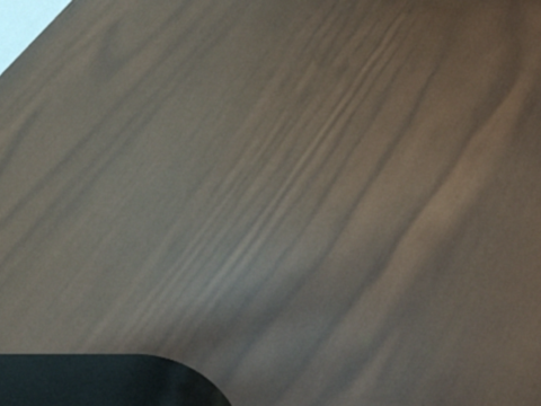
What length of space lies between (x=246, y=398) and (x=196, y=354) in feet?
0.106

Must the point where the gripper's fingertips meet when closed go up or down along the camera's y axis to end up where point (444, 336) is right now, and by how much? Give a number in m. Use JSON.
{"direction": "down", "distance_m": 0.023}

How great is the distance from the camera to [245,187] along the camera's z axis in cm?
36.2

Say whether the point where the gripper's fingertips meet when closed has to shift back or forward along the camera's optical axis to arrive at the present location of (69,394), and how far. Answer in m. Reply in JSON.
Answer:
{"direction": "back", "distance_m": 0.085}

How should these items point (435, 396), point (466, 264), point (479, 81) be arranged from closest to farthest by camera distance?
point (435, 396)
point (466, 264)
point (479, 81)

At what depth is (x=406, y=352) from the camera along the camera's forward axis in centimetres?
27.5

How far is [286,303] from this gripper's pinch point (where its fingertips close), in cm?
18.9

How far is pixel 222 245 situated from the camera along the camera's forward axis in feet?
1.132

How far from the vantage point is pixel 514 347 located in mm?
259

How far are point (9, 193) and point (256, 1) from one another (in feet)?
0.564

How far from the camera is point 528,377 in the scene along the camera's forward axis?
0.822ft

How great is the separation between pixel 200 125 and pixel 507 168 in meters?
0.163

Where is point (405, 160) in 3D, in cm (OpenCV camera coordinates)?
(5.5, -1.7, 33.1)

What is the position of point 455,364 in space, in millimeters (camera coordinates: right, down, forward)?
(61, 53, 264)

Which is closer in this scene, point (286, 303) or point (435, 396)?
point (435, 396)

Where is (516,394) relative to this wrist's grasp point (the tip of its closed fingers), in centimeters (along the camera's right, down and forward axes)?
(8.1, 3.7, 12.7)

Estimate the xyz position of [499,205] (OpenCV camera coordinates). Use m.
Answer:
(0.085, 0.001, 0.296)

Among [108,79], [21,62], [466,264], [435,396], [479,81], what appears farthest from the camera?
[21,62]

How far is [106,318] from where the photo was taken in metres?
0.347

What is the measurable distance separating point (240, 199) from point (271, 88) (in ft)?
0.230

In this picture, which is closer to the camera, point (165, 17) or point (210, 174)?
point (210, 174)

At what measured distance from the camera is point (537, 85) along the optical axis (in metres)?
0.326

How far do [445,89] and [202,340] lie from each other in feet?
0.485

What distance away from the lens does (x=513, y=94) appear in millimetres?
329

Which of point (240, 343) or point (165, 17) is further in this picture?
point (165, 17)

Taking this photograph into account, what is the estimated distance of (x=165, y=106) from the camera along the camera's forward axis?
429mm

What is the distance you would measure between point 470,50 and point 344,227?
0.339 ft
